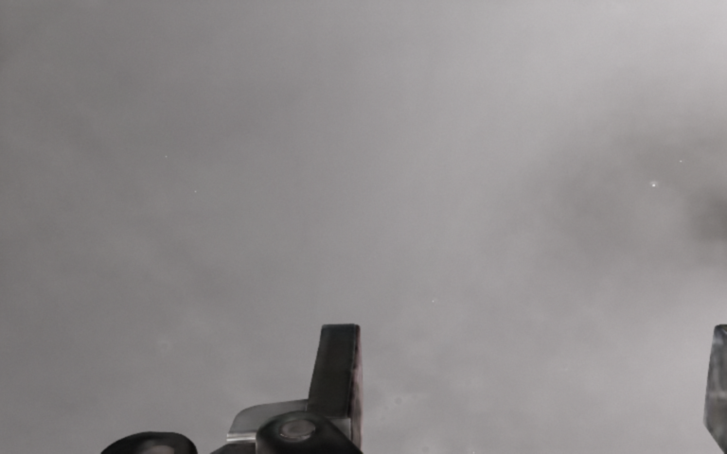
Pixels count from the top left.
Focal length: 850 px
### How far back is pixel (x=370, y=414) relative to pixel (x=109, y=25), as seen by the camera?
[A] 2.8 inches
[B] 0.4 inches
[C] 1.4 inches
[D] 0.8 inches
A

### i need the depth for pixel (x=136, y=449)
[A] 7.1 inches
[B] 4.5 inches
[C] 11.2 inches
B

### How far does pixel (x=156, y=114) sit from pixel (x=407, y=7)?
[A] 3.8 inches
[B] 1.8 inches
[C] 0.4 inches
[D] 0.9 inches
A

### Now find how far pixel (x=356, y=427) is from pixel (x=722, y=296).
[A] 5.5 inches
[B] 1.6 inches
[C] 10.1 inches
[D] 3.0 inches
C

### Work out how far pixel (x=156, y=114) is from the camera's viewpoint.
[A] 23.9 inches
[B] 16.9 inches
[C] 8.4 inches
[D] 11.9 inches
D

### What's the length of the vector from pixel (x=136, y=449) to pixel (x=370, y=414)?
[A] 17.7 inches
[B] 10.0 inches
B

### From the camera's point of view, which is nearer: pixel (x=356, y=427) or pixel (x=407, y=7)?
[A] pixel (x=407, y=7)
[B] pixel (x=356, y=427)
B

